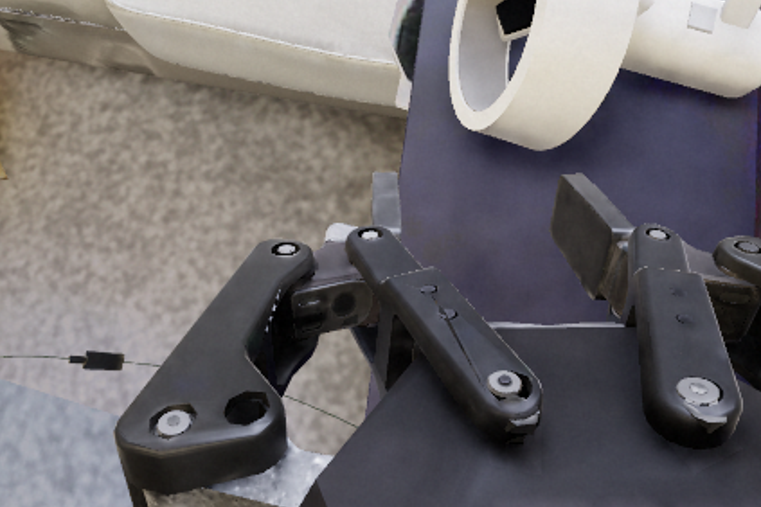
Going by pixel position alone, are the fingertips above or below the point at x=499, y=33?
Below
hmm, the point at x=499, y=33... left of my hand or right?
right
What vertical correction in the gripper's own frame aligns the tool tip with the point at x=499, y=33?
1.3 in up
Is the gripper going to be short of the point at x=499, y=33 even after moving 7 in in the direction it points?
No
